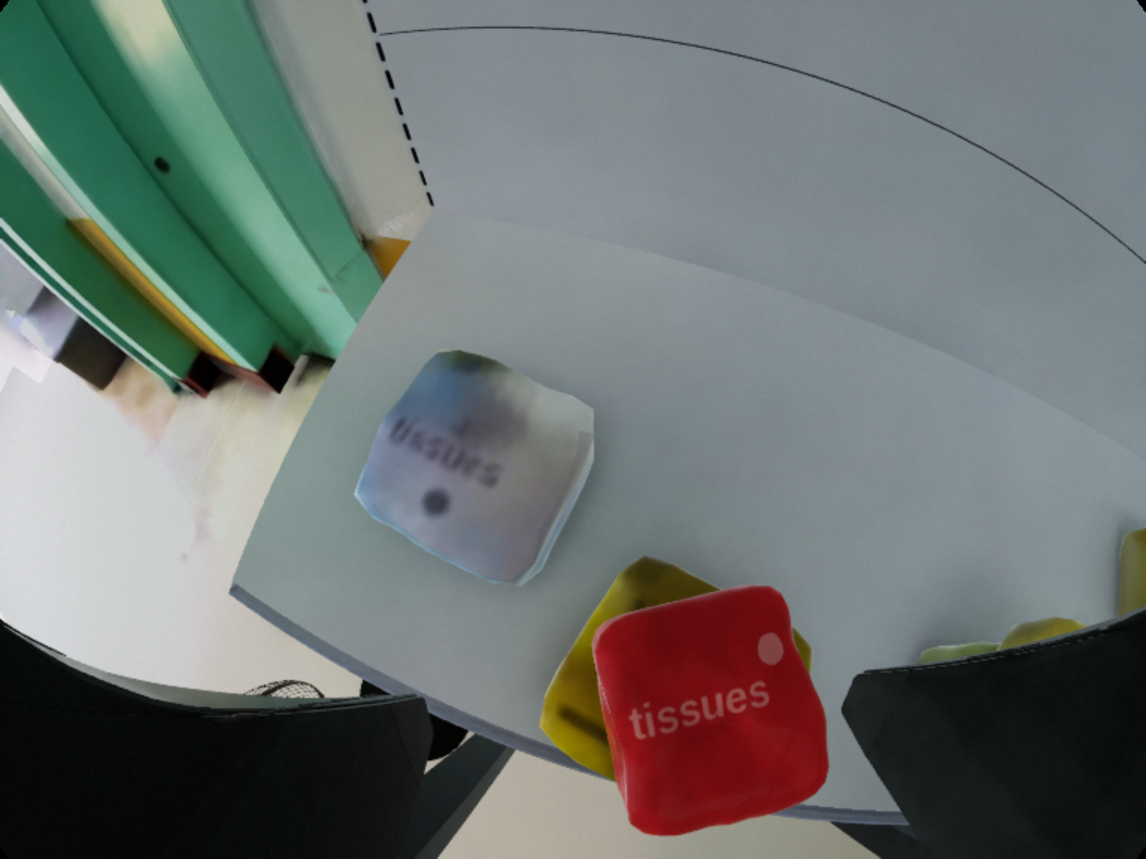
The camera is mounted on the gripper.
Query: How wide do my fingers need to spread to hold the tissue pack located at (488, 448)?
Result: roughly 109 mm
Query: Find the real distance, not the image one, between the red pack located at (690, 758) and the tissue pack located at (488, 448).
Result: roughly 163 mm
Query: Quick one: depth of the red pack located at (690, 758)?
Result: roughly 126 mm
